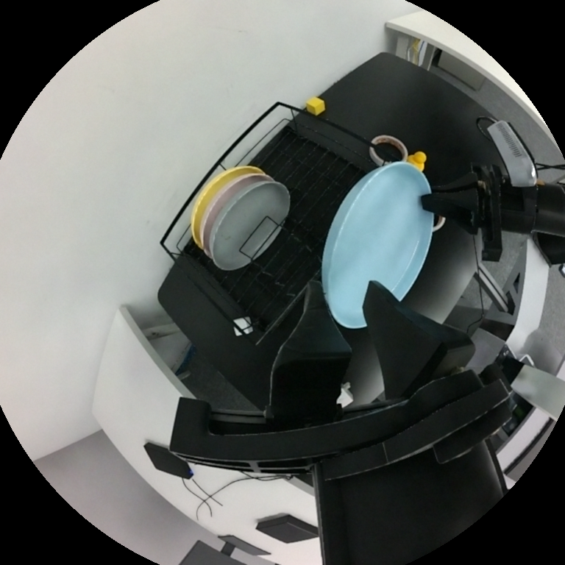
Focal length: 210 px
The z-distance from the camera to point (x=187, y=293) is 51.6 cm.
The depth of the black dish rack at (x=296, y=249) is 43.9 cm.
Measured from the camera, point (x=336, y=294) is 20.4 cm away.
